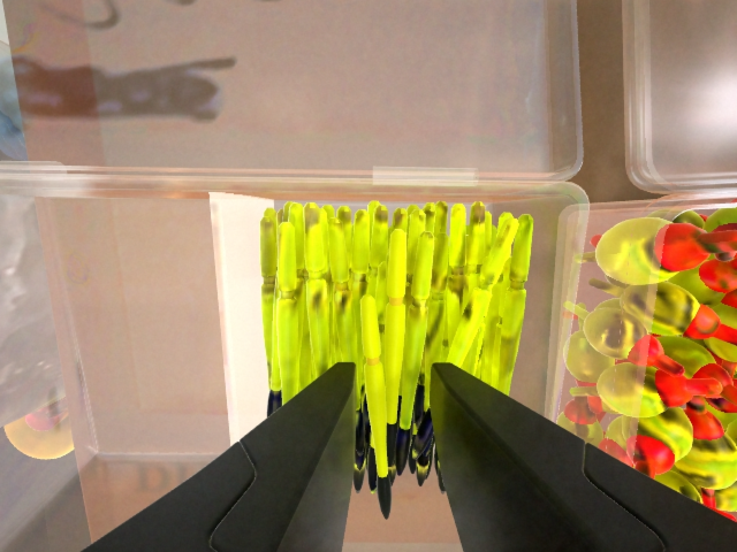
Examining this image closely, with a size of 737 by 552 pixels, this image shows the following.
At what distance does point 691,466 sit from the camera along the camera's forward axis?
8.7 cm

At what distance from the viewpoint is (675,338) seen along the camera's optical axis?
0.09m

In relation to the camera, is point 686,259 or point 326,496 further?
point 686,259

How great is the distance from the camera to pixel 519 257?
0.07m

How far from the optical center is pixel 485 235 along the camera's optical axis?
0.271 feet

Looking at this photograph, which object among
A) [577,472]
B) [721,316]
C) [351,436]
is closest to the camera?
[577,472]

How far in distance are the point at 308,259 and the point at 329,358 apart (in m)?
0.03

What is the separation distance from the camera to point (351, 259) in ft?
0.27

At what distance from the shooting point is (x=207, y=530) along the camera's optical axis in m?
0.03

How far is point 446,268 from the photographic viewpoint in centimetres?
8.2

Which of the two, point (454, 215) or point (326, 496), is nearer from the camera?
point (326, 496)

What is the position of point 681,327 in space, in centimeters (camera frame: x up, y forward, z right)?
(-1.2, 8.2, 7.1)

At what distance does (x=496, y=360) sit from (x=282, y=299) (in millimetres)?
51

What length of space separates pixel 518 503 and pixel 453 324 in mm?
46

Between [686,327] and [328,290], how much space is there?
0.08 m

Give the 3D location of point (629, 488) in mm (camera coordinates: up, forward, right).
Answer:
(-20, 35, 25)

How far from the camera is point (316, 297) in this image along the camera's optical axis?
7.5cm
